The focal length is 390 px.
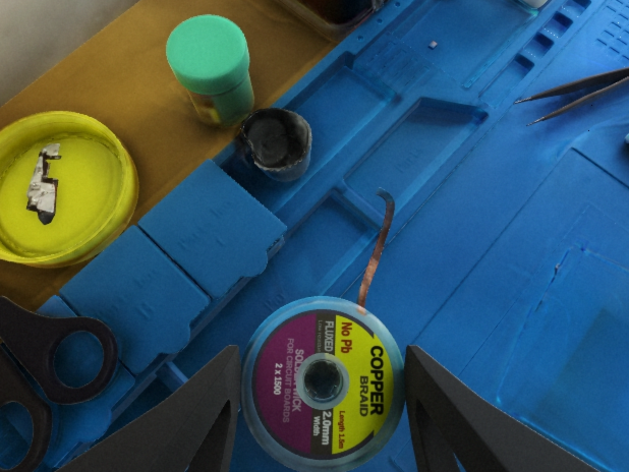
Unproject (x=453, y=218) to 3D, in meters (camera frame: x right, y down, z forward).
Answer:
(0.066, -0.008, 0.185)

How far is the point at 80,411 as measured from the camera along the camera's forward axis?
14.8 centimetres

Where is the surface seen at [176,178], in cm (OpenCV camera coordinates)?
(-6.8, -2.8, 19.3)

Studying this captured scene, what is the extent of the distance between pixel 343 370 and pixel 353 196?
0.295 feet

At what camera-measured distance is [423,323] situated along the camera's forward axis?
0.561ft

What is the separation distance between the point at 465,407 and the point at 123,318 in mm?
134

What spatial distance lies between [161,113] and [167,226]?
7.0 cm

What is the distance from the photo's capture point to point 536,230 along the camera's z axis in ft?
0.606

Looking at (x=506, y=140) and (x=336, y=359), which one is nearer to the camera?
(x=336, y=359)

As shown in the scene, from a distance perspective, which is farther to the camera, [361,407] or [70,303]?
[70,303]

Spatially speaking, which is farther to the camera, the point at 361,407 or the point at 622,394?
the point at 622,394

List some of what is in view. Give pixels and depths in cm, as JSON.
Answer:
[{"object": "small dark cylinder", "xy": [279, 158], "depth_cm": 19.0}, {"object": "yellow lid", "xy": [103, 205], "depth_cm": 18.6}, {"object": "black handled scissors", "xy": [25, 329], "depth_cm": 14.8}, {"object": "desoldering braid spool", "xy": [349, 409], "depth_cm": 11.1}, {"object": "small irregular fragment", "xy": [42, 198], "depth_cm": 18.6}]

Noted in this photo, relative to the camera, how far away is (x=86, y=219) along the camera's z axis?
0.605 ft

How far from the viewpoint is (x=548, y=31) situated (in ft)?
0.693

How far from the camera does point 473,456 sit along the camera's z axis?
67 millimetres

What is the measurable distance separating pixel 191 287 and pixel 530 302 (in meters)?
0.148

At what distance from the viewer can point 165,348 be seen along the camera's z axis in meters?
0.154

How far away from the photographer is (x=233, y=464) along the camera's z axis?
15.5 centimetres
